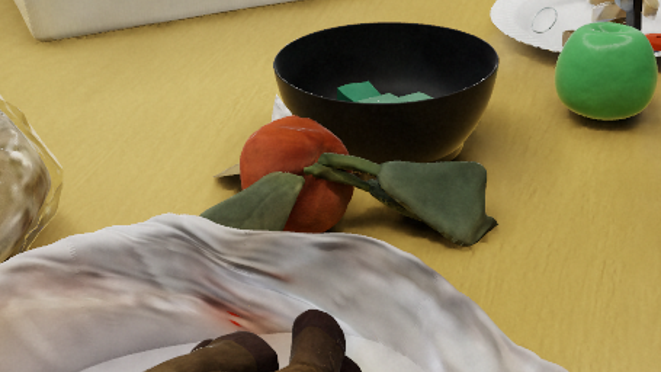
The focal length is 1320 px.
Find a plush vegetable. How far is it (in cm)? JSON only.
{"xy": [282, 196], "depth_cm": 85.6}
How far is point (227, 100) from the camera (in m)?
1.110
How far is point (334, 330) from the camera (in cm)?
69.2
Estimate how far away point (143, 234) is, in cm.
73.6
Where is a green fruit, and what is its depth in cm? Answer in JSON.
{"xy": [607, 67], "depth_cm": 100.0}
